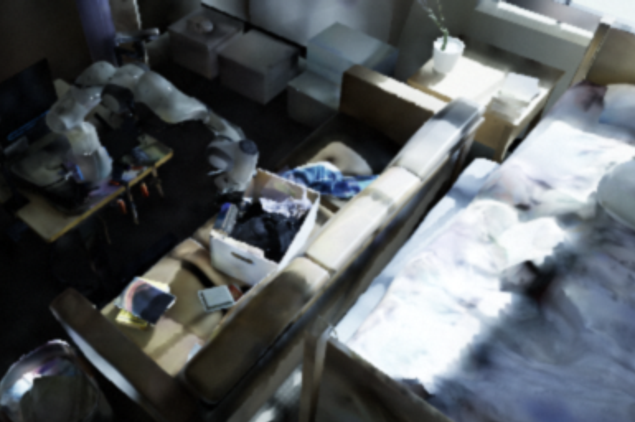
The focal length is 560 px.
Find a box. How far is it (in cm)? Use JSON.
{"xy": [258, 75], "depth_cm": 370.8}
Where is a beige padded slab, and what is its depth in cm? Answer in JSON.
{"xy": [375, 206], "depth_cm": 208.9}
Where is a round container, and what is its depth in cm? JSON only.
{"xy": [99, 419], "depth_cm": 227.4}
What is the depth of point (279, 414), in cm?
249.3
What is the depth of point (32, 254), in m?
3.109
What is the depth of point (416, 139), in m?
2.322
